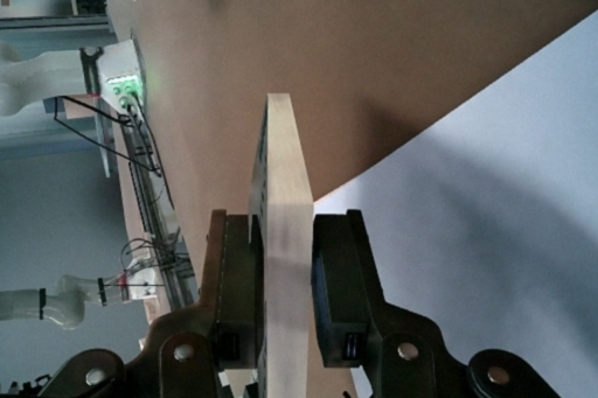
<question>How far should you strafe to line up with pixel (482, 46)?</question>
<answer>Right 3.6 inches.</answer>
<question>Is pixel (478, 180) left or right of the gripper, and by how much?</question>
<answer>Right 3.7 inches.</answer>
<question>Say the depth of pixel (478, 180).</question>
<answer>About 8.9 inches.</answer>
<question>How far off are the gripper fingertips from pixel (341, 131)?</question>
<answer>About 8.0 inches.</answer>
